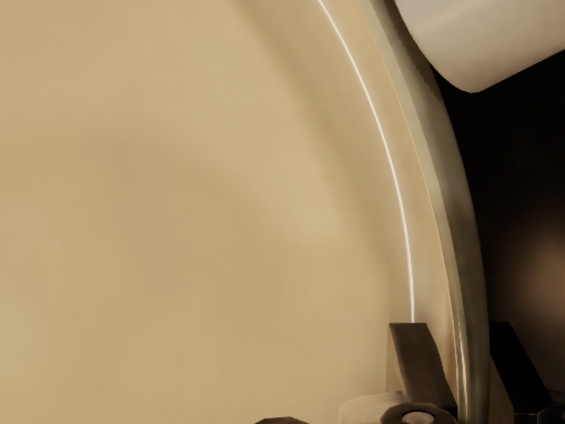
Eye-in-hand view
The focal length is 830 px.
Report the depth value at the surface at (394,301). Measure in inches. 7.1 in
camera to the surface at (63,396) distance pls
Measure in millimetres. 230 mm
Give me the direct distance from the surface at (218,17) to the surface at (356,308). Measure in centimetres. 7.2 cm
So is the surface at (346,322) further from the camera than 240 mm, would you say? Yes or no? no
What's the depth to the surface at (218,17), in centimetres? 18.6 cm
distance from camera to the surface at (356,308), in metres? 0.186 m
